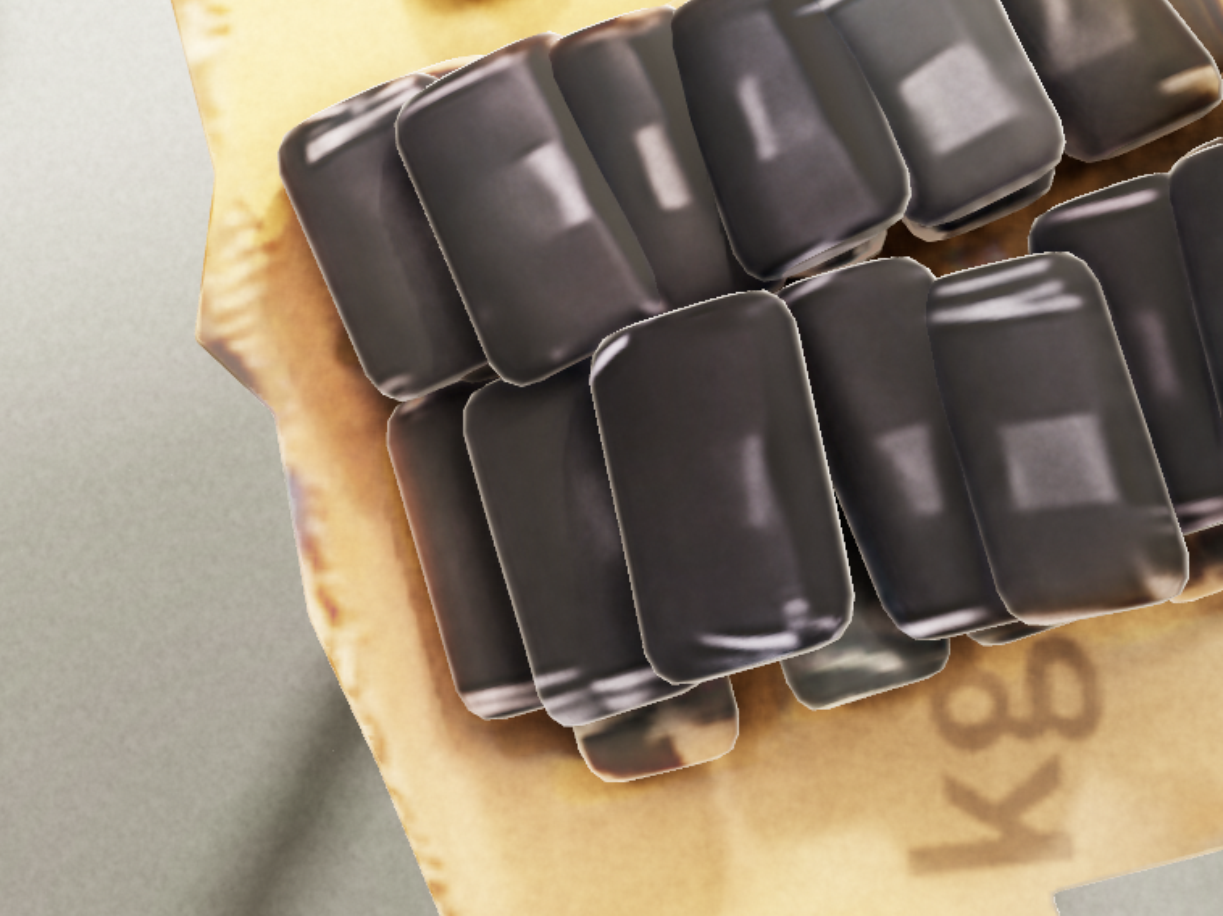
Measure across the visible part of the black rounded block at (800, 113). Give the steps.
Actual span ≈ 3.9 cm
Edge pixels: (700, 149), (871, 88)
Apparent span = √((871 - 700)² + (149 - 88)²) = 182 px
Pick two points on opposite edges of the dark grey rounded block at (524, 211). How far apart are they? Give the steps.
Actual span ≈ 4.0 cm
Edge pixels: (440, 248), (604, 178)
Apparent span = √((604 - 440)² + (248 - 178)²) = 178 px
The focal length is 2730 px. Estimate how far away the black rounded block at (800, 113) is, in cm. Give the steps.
Distance from the camera = focal length × actual span / apparent span = 2730 × 3.9 / 182 = 58.5 cm
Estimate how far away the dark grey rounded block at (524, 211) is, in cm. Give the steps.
Distance from the camera = focal length × actual span / apparent span = 2730 × 4.0 / 178 = 61.3 cm
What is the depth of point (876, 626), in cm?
60.2
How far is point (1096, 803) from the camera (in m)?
0.619
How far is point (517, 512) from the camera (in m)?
0.611
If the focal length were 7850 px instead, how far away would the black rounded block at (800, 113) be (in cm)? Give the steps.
Distance from the camera = focal length × actual span / apparent span = 7850 × 3.9 / 182 = 168.2 cm
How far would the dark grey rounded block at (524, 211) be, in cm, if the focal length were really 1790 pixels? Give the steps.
Distance from the camera = focal length × actual span / apparent span = 1790 × 4.0 / 178 = 40.2 cm
